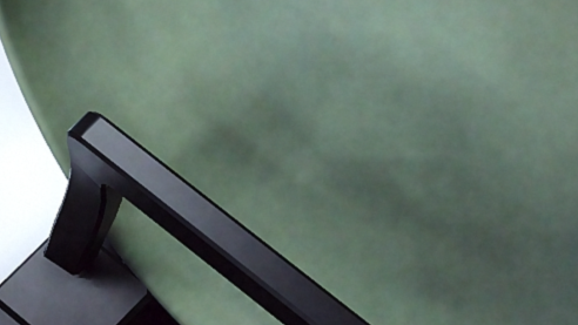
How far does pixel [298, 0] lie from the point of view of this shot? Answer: 55 centimetres.
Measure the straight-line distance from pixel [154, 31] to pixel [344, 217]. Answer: 6 centimetres.
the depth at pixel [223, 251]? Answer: 54 centimetres.
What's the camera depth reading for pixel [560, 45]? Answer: 50 centimetres.
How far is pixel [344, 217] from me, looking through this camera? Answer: 57 centimetres.
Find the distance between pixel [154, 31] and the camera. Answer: 58 centimetres.
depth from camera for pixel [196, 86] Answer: 58 centimetres.
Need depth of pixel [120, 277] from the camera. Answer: 59 centimetres.
